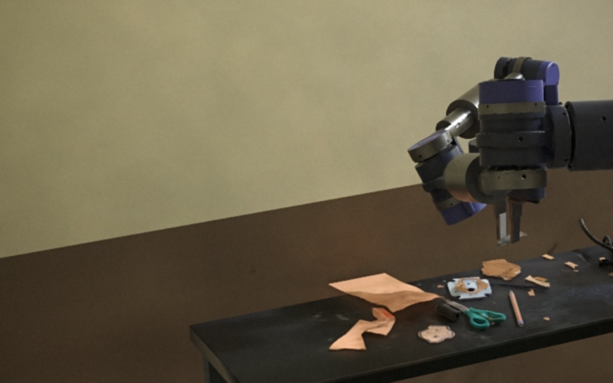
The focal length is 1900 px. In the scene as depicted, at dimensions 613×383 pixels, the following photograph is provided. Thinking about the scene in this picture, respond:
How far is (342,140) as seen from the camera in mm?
3558

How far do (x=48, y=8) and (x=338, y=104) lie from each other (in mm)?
589

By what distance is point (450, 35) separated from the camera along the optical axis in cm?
357.9

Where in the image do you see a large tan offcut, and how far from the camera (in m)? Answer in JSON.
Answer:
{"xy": [361, 327], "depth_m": 3.390}

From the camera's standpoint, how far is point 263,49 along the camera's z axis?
344.3 centimetres

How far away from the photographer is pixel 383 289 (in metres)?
3.561

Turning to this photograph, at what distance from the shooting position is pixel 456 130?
10.370 feet

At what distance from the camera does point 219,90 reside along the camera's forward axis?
11.266ft

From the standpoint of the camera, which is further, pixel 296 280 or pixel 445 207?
pixel 296 280

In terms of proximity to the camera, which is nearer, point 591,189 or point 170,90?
point 170,90

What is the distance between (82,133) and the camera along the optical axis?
3359mm

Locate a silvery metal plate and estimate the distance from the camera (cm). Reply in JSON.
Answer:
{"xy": [488, 290], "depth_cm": 352.8}

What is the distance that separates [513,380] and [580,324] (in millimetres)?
512

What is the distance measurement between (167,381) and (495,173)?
1.071m

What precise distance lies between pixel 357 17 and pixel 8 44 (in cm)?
65.3

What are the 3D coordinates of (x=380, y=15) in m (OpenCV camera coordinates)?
(0.136, -0.325, 3.511)

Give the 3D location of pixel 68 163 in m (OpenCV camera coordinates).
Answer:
(-0.422, -0.049, 3.366)

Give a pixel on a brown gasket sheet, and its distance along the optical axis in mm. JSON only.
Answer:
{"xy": [500, 269], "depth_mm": 3629}

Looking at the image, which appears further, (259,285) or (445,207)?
(259,285)

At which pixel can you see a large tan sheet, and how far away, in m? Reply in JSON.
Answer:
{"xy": [383, 285], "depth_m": 3.584}

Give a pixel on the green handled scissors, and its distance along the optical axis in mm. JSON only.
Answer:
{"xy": [481, 316], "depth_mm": 3411}

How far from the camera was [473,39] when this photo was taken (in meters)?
3.600
